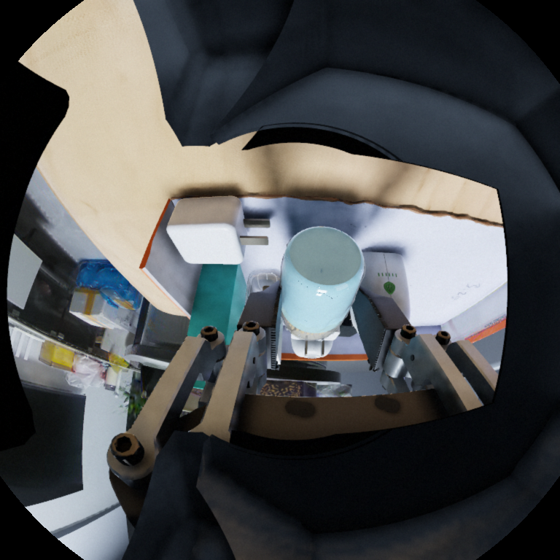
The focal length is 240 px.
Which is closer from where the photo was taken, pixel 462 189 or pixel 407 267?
pixel 462 189

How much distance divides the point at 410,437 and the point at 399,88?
1.10 inches

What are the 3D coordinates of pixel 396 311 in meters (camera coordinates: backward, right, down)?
(-0.088, 0.048, 0.013)

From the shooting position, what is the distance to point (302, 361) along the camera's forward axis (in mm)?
560

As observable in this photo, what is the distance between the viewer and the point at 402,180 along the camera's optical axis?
0.330 ft

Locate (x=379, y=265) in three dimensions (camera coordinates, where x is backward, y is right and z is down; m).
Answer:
(-0.141, 0.063, -0.009)

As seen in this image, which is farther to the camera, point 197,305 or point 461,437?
point 197,305

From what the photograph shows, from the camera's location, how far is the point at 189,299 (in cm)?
15.6

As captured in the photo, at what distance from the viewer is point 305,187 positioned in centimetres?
11.3

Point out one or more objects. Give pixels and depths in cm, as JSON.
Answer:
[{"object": "white carton", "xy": [82, 300], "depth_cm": 77.5}, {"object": "white square charger", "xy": [192, 233], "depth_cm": 10.9}, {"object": "white plastic bag", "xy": [86, 376], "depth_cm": 93.5}, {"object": "yellow package", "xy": [54, 350], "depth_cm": 76.5}, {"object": "light blue toothpick holder", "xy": [330, 294], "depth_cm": 9.4}]

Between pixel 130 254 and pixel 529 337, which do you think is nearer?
pixel 529 337

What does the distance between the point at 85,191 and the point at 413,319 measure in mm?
357

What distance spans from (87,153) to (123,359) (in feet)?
5.07

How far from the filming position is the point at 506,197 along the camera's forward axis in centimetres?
1.3

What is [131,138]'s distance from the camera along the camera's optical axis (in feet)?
0.27

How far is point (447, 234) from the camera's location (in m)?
0.13

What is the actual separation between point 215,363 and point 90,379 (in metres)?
1.55

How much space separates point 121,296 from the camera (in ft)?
2.80
